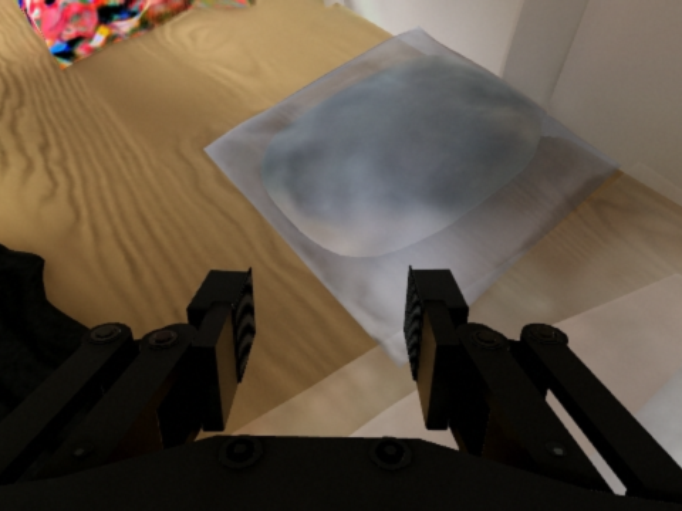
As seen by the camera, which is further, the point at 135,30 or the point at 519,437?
the point at 135,30

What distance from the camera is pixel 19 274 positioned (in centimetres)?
31.4

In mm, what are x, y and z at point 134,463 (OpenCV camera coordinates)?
(-22, 22, 53)

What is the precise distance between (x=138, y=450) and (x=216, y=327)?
0.076 ft

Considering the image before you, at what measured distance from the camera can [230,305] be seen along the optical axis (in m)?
0.090

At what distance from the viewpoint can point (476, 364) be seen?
74mm

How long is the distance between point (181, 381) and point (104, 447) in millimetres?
22

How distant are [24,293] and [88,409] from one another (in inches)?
3.65

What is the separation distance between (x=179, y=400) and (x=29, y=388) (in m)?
0.248

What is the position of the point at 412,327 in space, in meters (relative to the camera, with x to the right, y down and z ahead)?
(0.014, 0.014, 0.099)

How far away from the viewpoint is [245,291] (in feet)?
0.328

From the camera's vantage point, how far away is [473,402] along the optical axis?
8.3 cm

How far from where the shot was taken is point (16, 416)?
0.211 feet

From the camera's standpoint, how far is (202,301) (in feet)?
0.301

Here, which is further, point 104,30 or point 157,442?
point 104,30

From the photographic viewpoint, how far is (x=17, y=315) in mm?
299

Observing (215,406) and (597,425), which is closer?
(597,425)
